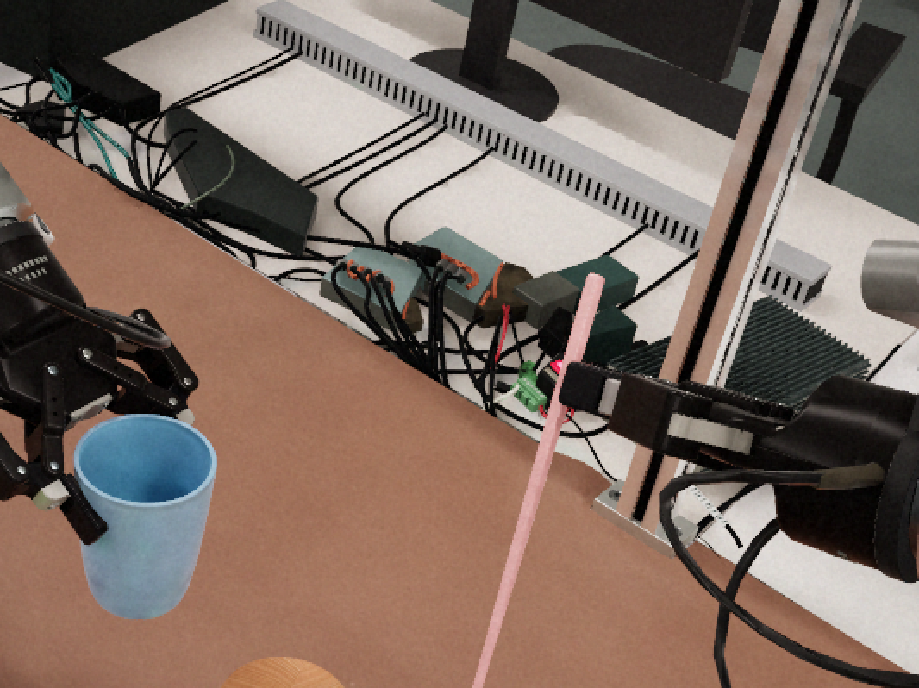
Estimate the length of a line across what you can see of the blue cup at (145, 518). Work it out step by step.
True size ≈ 11.9 cm
Edges: (145, 413), (145, 619)
Apparent size = 619 − 413 = 206 px
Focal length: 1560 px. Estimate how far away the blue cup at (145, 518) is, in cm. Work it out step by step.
Depth = focal length × true size ÷ apparent size = 1560 × 11.9 ÷ 206 = 90.1 cm
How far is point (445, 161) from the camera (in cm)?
179.3
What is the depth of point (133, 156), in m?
1.666
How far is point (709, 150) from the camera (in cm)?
192.2
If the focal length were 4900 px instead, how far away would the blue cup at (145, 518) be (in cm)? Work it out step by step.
Depth = focal length × true size ÷ apparent size = 4900 × 11.9 ÷ 206 = 283.1 cm
